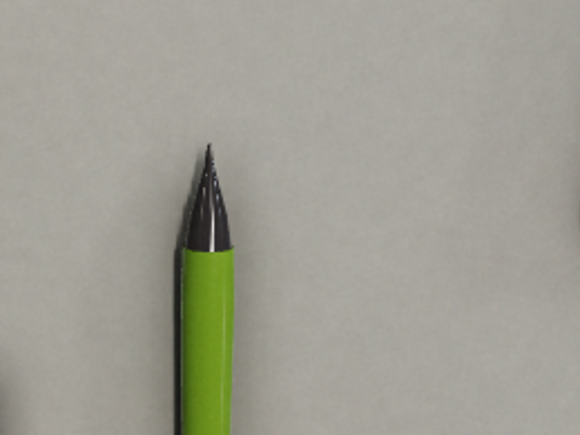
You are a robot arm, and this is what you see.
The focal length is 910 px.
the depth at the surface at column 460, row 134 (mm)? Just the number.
181
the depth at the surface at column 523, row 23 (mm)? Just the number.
180
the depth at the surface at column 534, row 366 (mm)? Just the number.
194
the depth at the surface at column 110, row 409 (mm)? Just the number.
175
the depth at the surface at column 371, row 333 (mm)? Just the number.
185
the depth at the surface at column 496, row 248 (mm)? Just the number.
187
